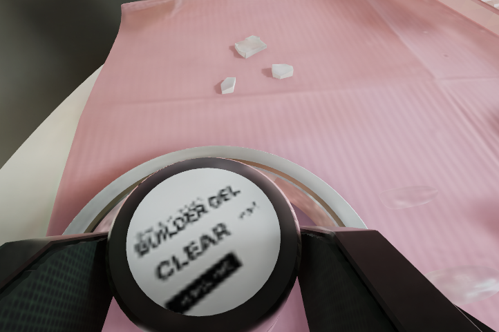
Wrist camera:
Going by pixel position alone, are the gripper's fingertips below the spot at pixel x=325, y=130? Yes.
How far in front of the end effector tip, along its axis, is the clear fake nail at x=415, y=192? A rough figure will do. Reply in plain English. Roughly 3 cm ahead of the tips.
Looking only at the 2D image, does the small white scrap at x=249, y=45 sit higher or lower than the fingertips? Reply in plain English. In the 2D image, the small white scrap at x=249, y=45 appears higher than the fingertips.
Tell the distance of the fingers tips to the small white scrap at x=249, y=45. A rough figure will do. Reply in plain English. roughly 12 cm
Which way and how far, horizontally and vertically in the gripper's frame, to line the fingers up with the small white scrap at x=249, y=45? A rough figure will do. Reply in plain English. Move 1 cm to the right and 6 cm up.
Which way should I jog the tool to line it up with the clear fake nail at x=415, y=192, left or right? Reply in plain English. Easy: right.
